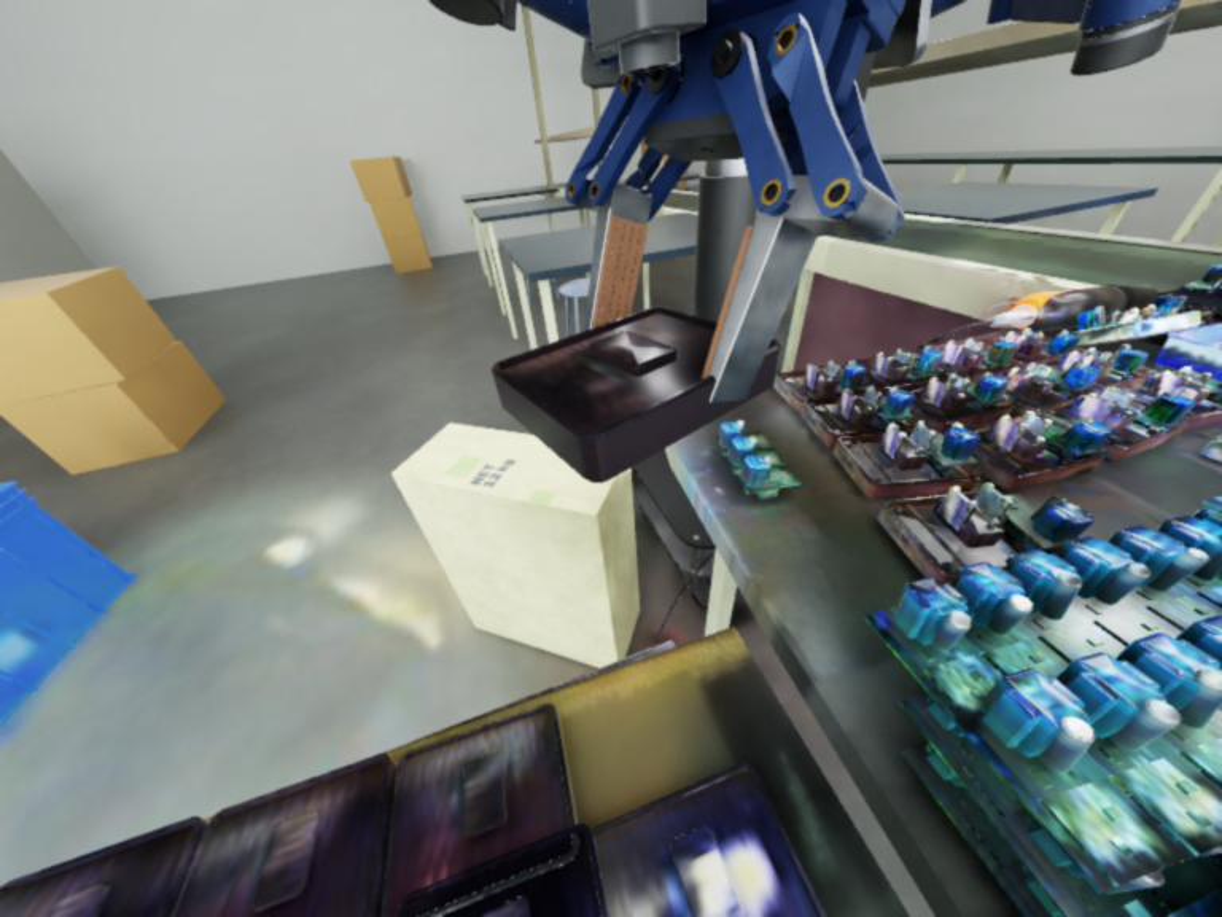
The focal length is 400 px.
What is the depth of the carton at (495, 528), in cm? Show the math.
True size: about 53.0 cm
Edge pixels: (406, 499), (637, 575)
Size in pixels = sqrt((637 - 406)^2 + (575 - 499)^2) = 243 px
Depth = focal length * true size / size in pixels = 400 * 53.0 / 243 = 87.2 cm
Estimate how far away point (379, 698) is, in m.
0.989
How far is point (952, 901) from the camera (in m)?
0.173
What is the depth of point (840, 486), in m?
0.376
